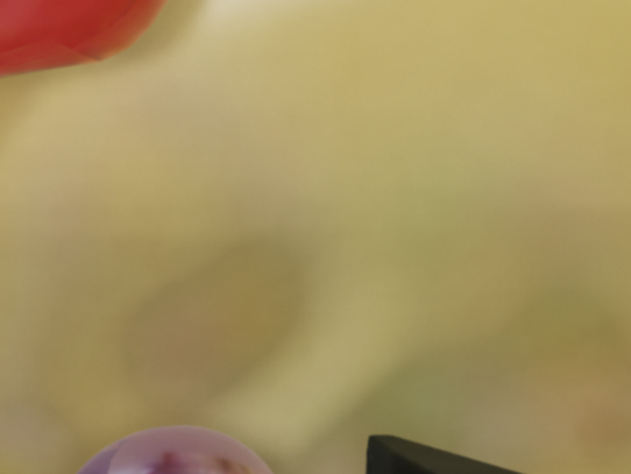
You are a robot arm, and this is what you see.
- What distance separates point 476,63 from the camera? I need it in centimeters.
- 7.5 cm or so.
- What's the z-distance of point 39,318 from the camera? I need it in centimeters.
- About 8.6 cm from the camera.
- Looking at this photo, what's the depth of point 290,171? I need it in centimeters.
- 7.9 cm, roughly.
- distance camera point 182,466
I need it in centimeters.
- It's about 7.6 cm away.
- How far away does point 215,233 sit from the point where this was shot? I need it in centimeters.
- About 8.2 cm.
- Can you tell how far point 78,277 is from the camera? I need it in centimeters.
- Somewhere near 8.4 cm.
